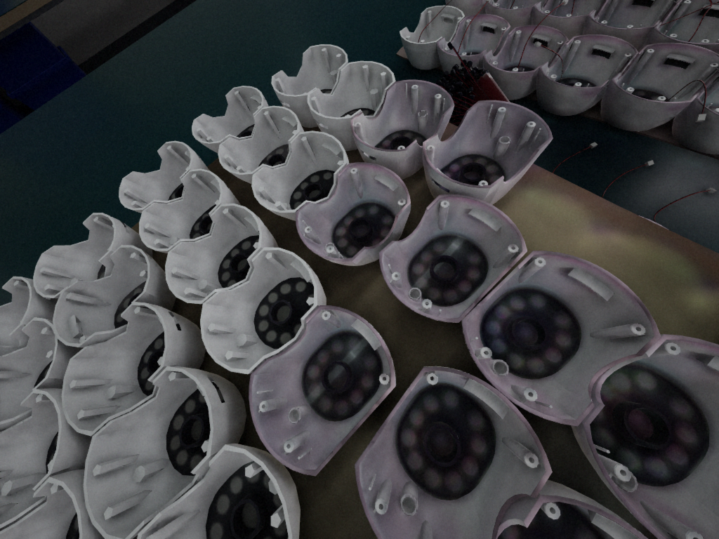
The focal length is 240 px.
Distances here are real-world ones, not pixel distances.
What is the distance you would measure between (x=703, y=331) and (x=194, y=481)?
0.978 feet

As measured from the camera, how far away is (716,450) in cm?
11.4

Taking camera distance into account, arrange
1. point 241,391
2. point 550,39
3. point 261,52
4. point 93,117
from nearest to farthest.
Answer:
point 241,391
point 550,39
point 261,52
point 93,117

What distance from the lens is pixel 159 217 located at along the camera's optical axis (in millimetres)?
224

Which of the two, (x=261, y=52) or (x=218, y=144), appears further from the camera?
(x=261, y=52)

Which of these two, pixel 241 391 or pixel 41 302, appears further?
pixel 41 302

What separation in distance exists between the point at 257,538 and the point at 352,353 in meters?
0.11

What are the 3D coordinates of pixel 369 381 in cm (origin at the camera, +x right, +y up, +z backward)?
(0.7, -7.3, -15.7)

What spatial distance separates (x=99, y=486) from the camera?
137mm

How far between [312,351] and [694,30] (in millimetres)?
511

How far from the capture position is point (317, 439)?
13.8 centimetres

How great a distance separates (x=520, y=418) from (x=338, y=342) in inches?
4.26

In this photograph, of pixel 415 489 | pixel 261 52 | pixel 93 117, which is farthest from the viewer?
pixel 93 117

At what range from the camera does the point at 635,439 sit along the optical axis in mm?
117

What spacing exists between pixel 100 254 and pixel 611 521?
0.41 m

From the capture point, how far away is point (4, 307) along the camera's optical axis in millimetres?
222

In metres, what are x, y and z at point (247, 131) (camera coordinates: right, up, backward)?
(-0.127, 0.156, -0.273)

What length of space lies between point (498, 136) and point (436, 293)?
0.14 m

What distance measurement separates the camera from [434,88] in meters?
0.20

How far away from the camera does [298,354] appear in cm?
16.4

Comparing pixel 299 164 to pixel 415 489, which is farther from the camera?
pixel 299 164

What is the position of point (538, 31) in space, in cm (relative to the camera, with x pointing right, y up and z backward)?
(20.4, 27.2, -27.5)

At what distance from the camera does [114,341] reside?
0.18m
